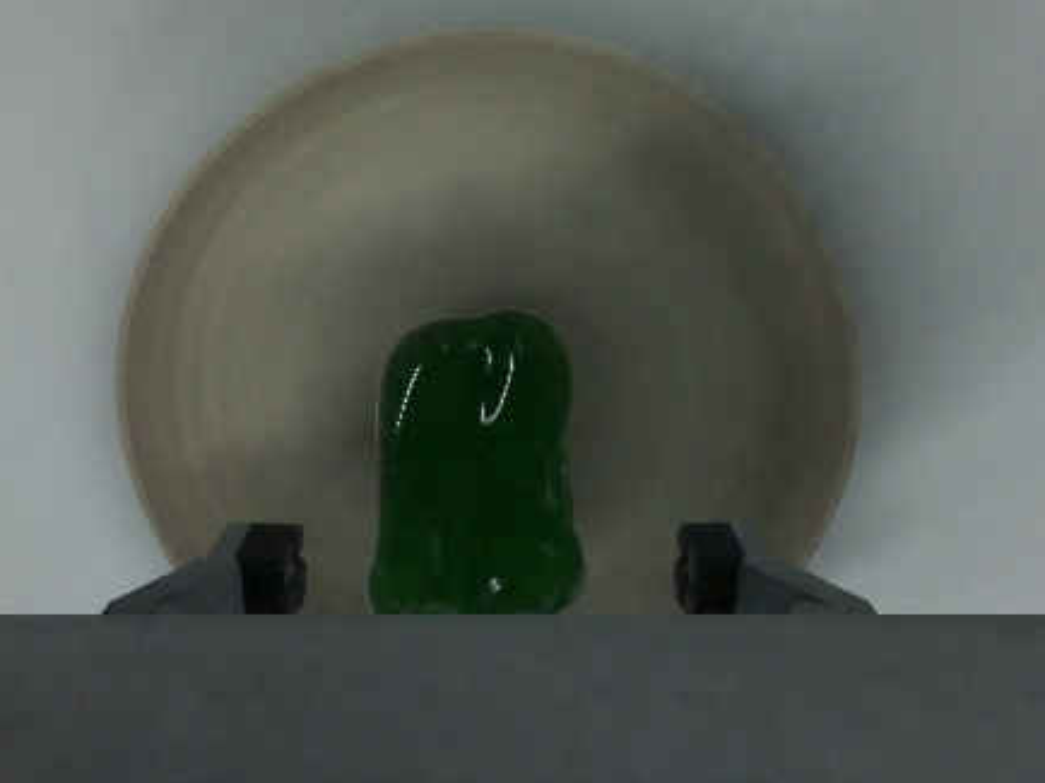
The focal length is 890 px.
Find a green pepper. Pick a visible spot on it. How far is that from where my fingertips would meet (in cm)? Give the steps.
Where the fingertips would meet: pixel (490, 550), depth ~ 18.7 cm
Green pepper: pixel (489, 507), depth ~ 24.4 cm
Ahead = object depth - fingertip depth = 24.4 - 18.7 = 5.7 cm
Right of the fingertips ~ -0.1 cm
Down from the fingertips ~ -0.1 cm
Distance = sqrt(ahead**2 + right**2 + down**2) = sqrt(5.7**2 + (-0.1)**2 + (-0.1)**2) = 5.7 cm
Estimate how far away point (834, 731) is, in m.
0.109
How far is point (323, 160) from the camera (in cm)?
26.5
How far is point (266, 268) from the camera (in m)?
0.278
